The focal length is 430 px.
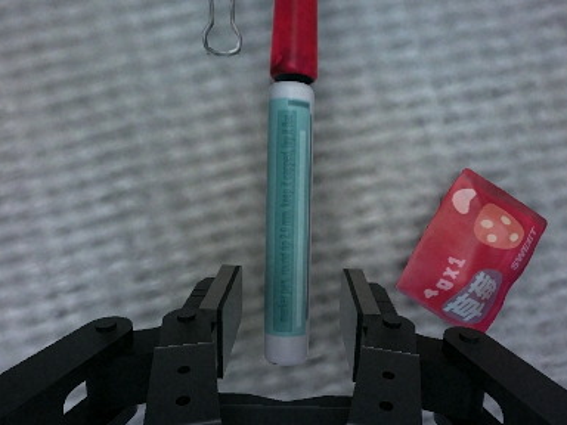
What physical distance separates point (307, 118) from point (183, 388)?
0.10 meters

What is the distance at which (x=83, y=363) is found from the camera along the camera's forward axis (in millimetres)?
94

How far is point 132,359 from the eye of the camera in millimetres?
105

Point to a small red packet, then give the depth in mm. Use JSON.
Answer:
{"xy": [483, 232], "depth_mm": 157}

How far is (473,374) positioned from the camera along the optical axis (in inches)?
3.75

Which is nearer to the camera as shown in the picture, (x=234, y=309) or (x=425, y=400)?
(x=425, y=400)

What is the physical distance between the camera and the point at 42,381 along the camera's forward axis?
87 millimetres

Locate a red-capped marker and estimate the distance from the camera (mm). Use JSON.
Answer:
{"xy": [296, 129], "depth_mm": 152}

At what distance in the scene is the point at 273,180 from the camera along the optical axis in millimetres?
153

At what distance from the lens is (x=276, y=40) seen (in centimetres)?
15.3

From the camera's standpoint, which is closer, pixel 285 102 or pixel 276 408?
pixel 276 408

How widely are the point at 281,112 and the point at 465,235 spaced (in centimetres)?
8.3

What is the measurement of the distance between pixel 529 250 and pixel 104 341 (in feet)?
0.49

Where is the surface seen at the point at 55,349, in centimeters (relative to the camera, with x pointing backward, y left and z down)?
(-9.9, 5.1, 3.0)

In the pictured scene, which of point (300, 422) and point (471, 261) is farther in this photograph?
point (471, 261)

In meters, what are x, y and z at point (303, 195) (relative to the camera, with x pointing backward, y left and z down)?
(-0.153, -0.007, -0.006)

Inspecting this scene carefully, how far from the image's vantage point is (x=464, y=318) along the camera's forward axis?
6.34 inches

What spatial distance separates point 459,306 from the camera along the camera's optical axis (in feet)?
0.52

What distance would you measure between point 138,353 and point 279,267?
5.9 cm
